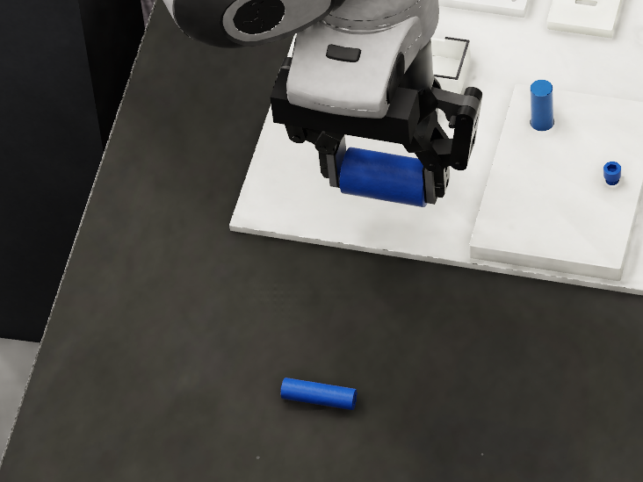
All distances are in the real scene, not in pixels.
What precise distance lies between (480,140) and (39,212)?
53.7 centimetres

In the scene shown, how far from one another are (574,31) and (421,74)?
275mm

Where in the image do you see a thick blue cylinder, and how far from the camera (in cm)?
(372, 166), 243.9 cm

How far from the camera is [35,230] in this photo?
296.0 cm

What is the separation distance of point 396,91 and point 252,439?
0.856ft

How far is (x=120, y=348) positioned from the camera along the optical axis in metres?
2.438

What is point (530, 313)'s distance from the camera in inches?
95.86

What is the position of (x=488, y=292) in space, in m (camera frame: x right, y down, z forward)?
(0.113, 0.035, 2.448)

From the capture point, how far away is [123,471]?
2373mm

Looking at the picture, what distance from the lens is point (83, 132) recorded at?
112.13 inches

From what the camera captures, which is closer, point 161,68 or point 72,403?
point 72,403

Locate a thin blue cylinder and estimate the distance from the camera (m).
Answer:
(342, 393), 2.385 m

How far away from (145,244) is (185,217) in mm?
36

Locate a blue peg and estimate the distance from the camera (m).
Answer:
(539, 113), 2.497 m

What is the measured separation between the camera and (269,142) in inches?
99.88

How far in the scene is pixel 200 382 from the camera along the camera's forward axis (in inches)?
95.11

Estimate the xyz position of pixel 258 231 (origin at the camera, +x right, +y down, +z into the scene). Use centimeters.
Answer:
(-4.3, -0.7, 248.9)

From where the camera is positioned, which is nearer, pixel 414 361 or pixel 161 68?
pixel 414 361

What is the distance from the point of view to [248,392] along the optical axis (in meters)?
2.408
